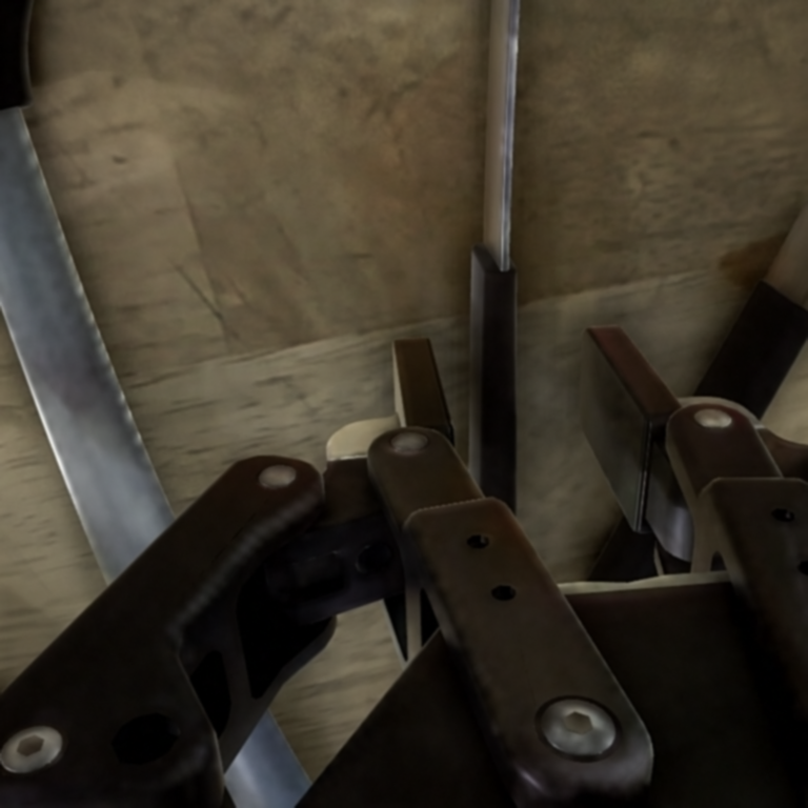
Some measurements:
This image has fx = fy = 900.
the surface at (138,147) ahead of fingertips along the tool axis:
0.8 centimetres
shift to point the fingers at the surface at (126,206):
6.7 centimetres left / 3.3 centimetres up
TCP correction for the surface at (152,192):
6.3 centimetres left / 3.6 centimetres up
side shift to align with the surface at (138,147):
6.4 centimetres left
